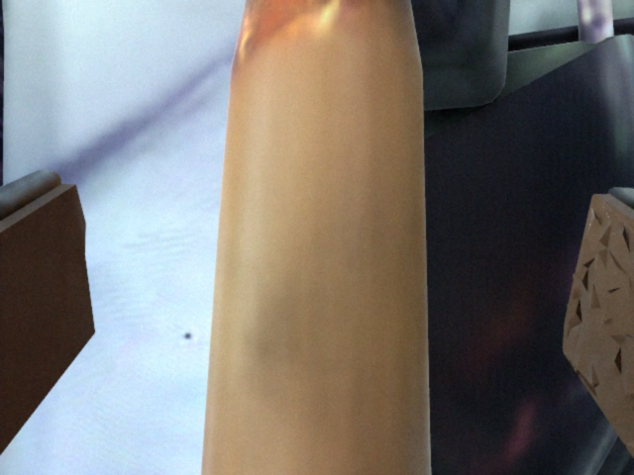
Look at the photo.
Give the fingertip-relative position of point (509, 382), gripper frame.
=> Right by 5.2 centimetres, down by 6.5 centimetres, forward by 6.6 centimetres
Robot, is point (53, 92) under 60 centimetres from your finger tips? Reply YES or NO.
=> YES
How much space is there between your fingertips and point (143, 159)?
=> 23.6 centimetres
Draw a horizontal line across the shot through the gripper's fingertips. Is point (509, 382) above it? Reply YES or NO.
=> NO
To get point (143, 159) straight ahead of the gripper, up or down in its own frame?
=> Down
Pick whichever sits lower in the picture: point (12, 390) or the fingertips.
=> Point (12, 390)
